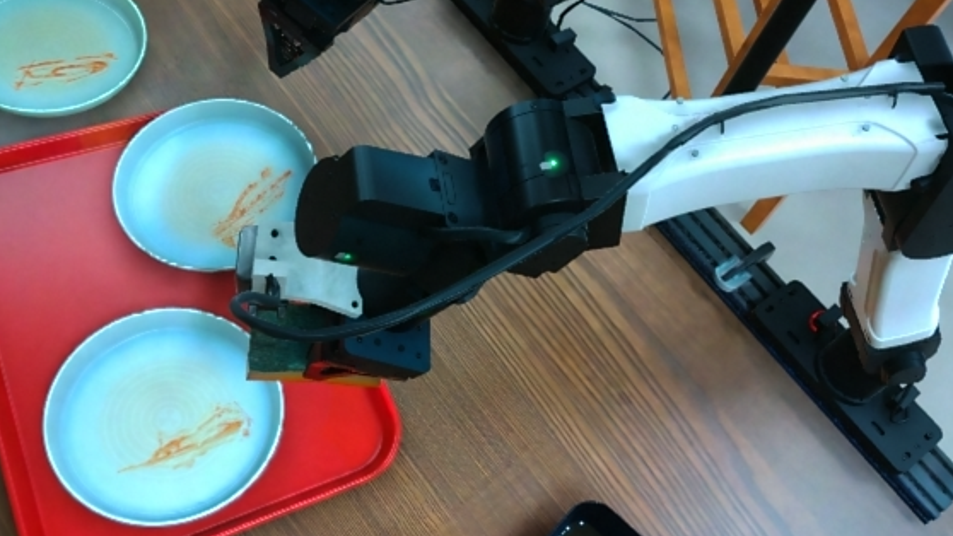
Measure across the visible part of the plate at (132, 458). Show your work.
Actual size ≈ 18.1 cm
Edges: (103, 328), (219, 508)
Apparent size = √((219 − 103)² + (508 − 328)²) = 214 px
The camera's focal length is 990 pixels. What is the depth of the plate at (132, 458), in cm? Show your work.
Depth = focal length × actual size / apparent size = 990 × 18.1 / 214 = 83.7 cm
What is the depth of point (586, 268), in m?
0.98
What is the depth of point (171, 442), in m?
0.80
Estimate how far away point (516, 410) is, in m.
0.89
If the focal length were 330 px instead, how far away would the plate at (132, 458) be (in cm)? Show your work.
Depth = focal length × actual size / apparent size = 330 × 18.1 / 214 = 27.9 cm
